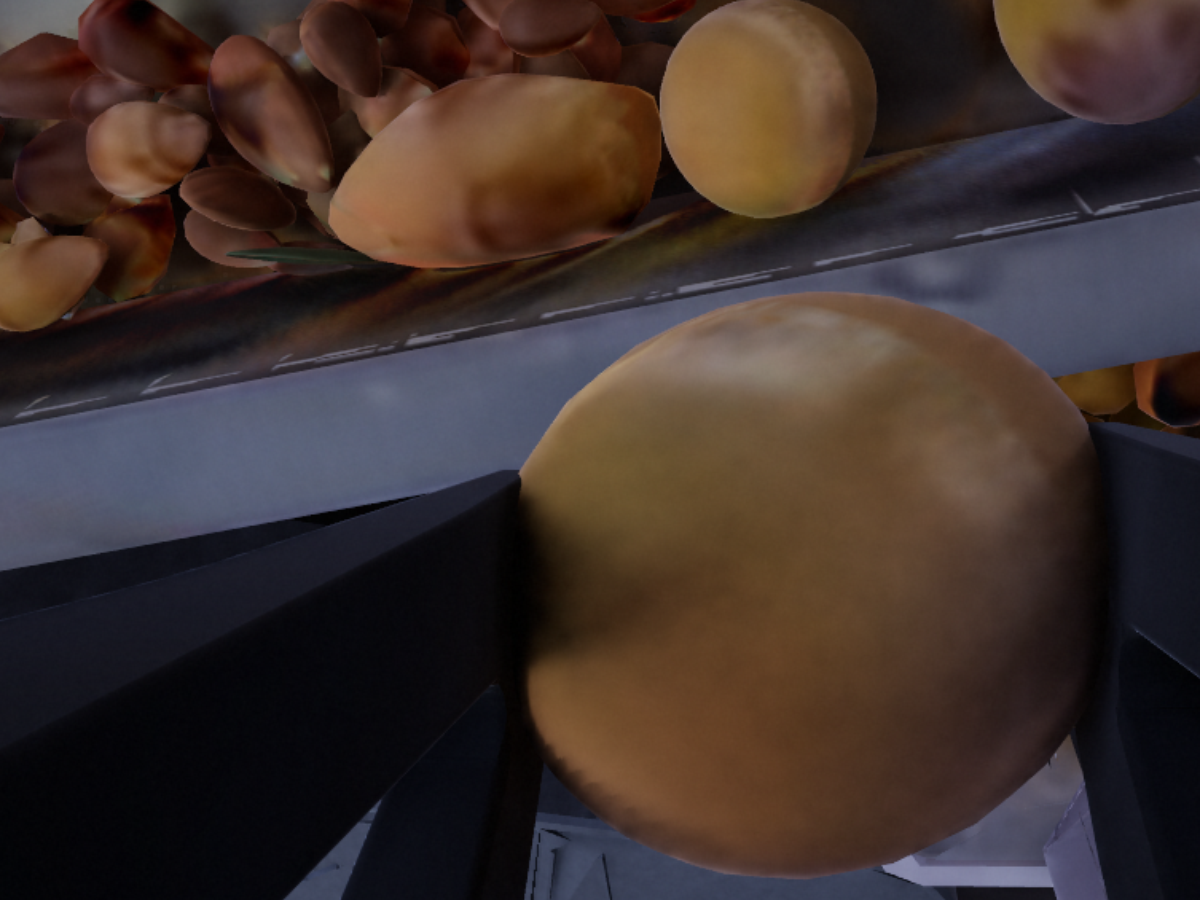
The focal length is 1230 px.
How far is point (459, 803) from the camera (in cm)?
6.5
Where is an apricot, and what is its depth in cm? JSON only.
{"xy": [595, 176], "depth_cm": 20.5}
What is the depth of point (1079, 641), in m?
0.066
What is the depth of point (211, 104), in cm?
21.1
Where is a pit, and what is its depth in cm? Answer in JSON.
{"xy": [337, 27], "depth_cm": 19.6}
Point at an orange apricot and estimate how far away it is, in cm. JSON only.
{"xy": [800, 669], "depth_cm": 6.0}
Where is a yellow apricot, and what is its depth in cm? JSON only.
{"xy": [775, 64], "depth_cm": 19.0}
